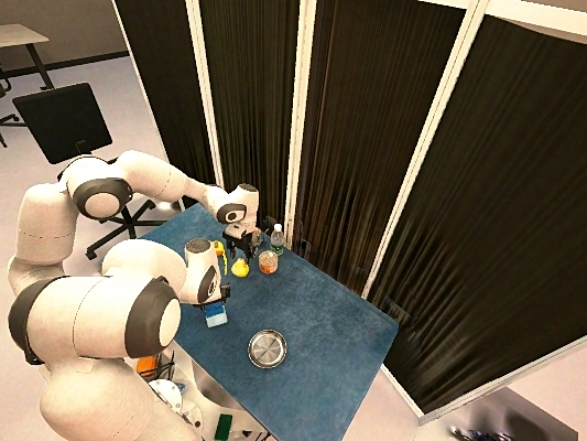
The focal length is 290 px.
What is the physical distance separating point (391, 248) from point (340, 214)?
0.260 meters

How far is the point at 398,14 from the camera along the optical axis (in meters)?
0.742

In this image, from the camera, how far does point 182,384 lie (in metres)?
1.495

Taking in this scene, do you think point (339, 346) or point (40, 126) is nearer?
point (339, 346)

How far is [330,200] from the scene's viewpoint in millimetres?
1258

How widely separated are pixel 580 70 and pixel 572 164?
18.7 centimetres

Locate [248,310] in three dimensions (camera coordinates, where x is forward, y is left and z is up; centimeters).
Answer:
(116.8, 17.8, -35.8)

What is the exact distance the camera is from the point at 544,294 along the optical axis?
0.761 m

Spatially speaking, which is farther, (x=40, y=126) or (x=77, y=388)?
(x=40, y=126)

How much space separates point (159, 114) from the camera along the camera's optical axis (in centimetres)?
168.7

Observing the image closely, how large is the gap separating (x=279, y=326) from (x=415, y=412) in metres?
1.042

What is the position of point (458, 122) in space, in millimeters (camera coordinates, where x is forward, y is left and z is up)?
(745, -434, 256)

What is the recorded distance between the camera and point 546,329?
0.801 metres

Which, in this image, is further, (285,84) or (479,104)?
(285,84)

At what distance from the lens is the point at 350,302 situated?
48.01 inches

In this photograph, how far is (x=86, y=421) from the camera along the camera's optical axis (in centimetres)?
38.6

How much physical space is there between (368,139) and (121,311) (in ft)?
2.872
